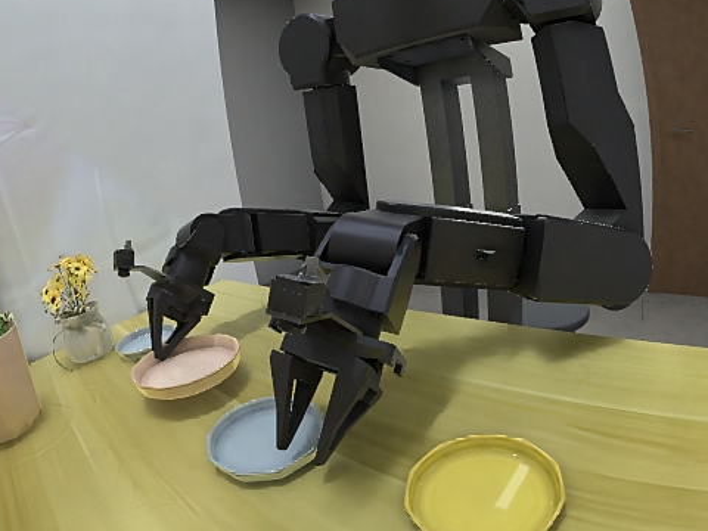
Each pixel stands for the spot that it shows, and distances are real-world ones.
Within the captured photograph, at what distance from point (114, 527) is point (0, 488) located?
0.596 feet

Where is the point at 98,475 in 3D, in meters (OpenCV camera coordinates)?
(-0.245, 0.197, 0.271)

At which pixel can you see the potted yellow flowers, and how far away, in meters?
(87, 331), 0.510 meters

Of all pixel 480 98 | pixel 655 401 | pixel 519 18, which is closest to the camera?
pixel 655 401

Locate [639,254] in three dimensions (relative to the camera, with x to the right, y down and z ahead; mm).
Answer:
(312, -14, 341)

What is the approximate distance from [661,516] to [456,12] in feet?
1.818

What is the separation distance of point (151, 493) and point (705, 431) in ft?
1.530

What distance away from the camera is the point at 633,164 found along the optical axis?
1.144ft

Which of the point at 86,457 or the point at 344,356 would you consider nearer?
the point at 344,356

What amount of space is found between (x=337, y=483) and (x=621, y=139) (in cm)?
44.8

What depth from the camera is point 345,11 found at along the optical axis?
50.5 centimetres

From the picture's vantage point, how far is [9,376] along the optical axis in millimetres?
315

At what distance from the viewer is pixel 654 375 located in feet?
0.944

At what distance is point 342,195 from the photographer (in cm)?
73.4

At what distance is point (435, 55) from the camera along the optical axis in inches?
21.11

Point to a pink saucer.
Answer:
(165, 379)

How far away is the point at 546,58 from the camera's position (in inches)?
14.36

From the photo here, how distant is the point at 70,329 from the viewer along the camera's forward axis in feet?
1.634

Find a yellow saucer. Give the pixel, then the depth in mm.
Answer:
[506,496], 213 mm

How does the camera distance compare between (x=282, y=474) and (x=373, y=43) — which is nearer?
(x=282, y=474)
